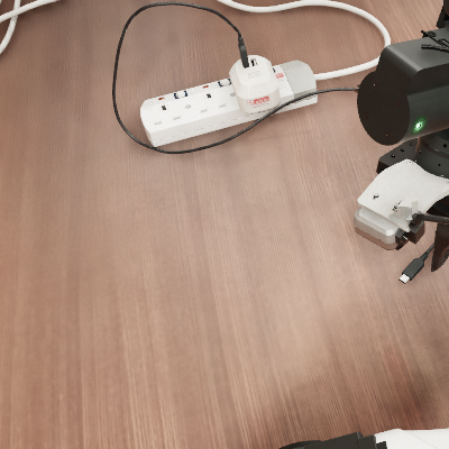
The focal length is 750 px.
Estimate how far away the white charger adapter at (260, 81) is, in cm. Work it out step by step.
Real size ≈ 5.1 cm
Opposite edges: (233, 90), (276, 77)
Apparent size = √((276 - 233)² + (90 - 77)²) = 45 px
Distance from the camera = focal length × real size / apparent size = 750 × 5.1 / 45 = 85.0 cm
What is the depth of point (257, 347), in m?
0.697
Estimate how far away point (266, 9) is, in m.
1.002
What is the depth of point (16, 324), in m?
0.733
